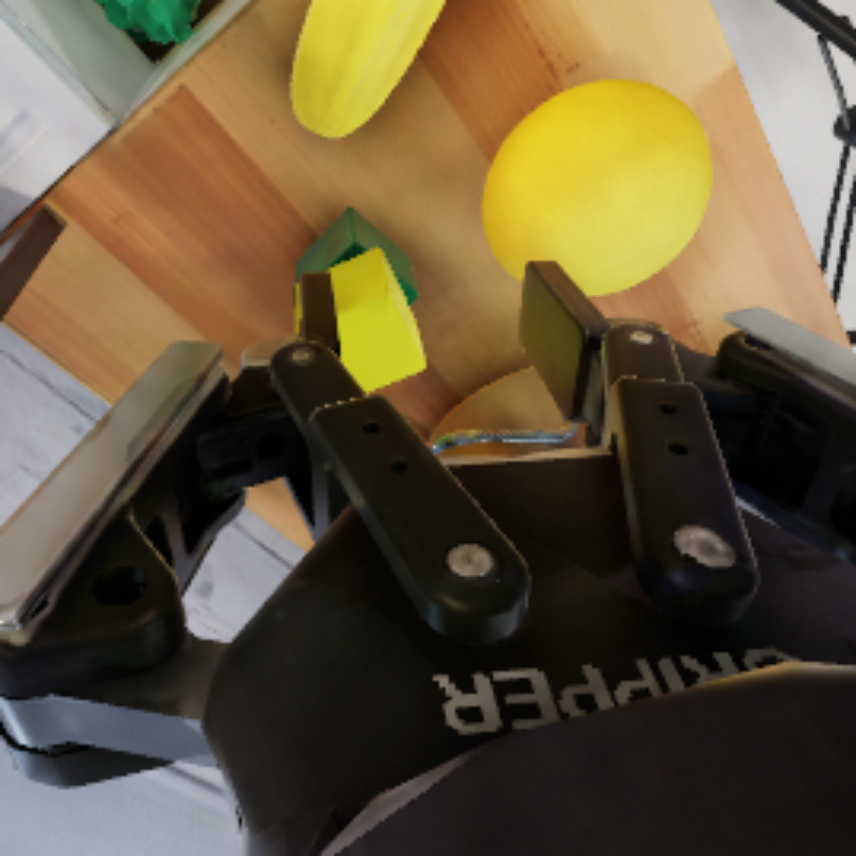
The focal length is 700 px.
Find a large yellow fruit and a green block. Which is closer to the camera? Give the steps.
Large yellow fruit: at (625, 170), depth ~ 18.0 cm
Green block: at (345, 246), depth ~ 21.7 cm
Compare the depths: 18.0 < 21.7
Closer to the camera: large yellow fruit
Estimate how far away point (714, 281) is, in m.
0.263
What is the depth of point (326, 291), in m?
0.150
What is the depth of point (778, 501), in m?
0.120
